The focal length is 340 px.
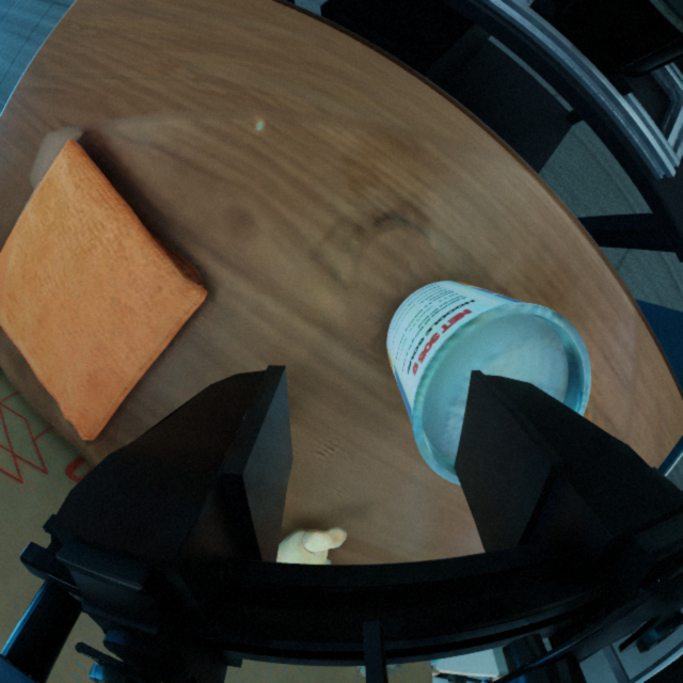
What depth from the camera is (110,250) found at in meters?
0.155

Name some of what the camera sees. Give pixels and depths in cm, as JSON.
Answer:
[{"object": "orange towel", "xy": [128, 296], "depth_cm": 16.2}]

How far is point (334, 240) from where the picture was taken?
0.529 feet

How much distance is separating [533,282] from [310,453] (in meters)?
0.159

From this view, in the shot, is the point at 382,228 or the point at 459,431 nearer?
the point at 459,431

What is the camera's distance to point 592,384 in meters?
0.179

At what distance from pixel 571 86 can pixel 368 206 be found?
187 mm

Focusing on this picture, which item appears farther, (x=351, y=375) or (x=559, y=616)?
(x=351, y=375)

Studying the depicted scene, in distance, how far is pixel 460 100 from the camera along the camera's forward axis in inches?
23.55

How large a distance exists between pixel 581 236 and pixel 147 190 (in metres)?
0.243

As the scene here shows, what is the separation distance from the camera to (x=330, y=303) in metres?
0.169

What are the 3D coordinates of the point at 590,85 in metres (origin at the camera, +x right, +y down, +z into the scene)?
(0.171, -0.175, 0.143)

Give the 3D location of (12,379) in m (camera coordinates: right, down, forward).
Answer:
(-0.270, 0.031, 0.188)

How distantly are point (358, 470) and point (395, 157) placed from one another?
174 millimetres

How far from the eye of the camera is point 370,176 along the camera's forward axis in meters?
0.153

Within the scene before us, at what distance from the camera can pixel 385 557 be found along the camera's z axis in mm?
217

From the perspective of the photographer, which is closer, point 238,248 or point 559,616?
point 559,616

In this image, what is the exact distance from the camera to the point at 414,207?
0.156 meters
